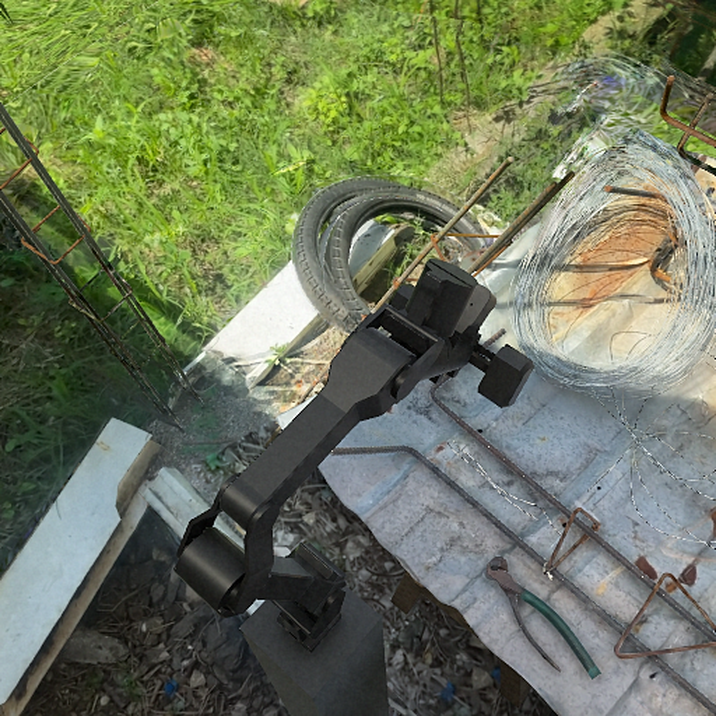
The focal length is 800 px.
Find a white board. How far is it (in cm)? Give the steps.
Pixel: (86, 515)
Endpoints: (23, 542), (97, 588)
Apparent size = sqrt((97 - 23)^2 + (588 - 542)^2) = 87 px
Physical size: about 21.8 cm
Depth = focal length * physical size / apparent size = 800 * 21.8 / 87 = 200.5 cm
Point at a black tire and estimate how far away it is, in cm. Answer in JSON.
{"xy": [416, 204], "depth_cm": 240.7}
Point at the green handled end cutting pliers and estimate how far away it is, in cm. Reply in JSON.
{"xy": [505, 585], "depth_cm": 108.7}
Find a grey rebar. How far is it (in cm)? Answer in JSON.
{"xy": [430, 466], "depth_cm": 120.1}
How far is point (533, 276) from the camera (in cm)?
141.0
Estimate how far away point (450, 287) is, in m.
0.785
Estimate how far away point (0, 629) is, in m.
1.879
